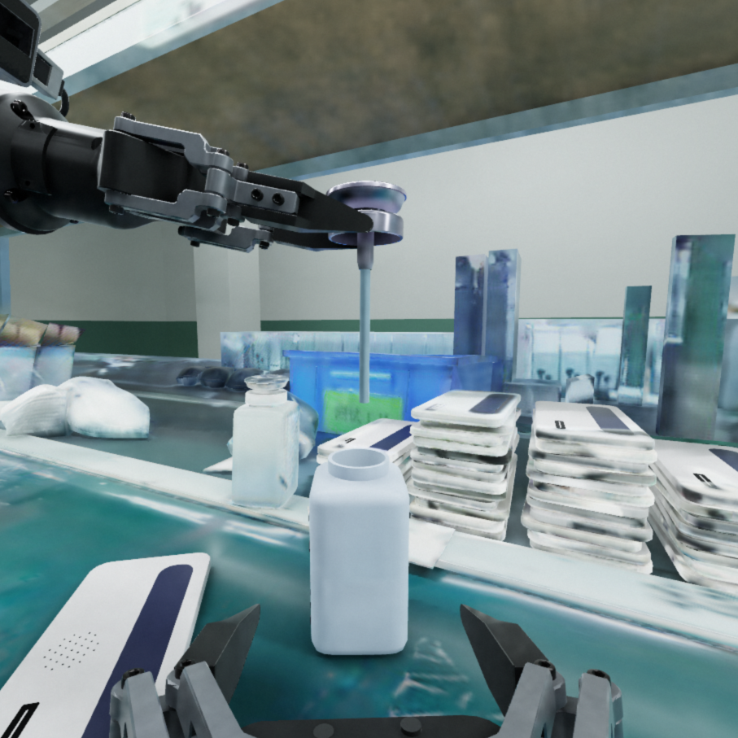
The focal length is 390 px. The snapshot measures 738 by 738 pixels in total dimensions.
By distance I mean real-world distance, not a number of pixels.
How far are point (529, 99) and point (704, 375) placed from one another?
0.536 meters

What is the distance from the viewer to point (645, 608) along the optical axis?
9.51 inches

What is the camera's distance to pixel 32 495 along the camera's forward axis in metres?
0.395

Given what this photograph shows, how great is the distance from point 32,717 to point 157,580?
0.301ft

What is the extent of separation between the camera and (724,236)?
662 mm

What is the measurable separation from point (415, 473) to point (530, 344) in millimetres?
891

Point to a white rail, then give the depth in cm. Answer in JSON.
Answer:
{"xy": [504, 565], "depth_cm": 28.0}

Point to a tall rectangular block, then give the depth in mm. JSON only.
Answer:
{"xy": [693, 328], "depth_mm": 690}

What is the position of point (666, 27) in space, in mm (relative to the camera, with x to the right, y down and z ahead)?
(347, -399, 479)

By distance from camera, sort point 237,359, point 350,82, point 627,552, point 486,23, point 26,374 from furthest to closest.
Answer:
point 237,359
point 26,374
point 350,82
point 486,23
point 627,552

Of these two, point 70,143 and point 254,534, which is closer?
point 70,143

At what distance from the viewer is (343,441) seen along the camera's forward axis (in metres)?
0.418

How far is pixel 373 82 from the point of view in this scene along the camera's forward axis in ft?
1.858

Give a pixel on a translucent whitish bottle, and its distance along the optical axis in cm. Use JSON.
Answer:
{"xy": [277, 476], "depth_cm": 35.6}

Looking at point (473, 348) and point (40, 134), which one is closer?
point (40, 134)

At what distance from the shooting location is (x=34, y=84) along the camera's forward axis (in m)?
0.244

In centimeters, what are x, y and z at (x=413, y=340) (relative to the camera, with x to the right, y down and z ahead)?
(15.6, -10.0, 140.6)

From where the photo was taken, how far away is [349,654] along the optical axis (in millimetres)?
208

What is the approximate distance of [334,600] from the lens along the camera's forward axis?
0.668ft

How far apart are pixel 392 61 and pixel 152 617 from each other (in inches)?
25.40
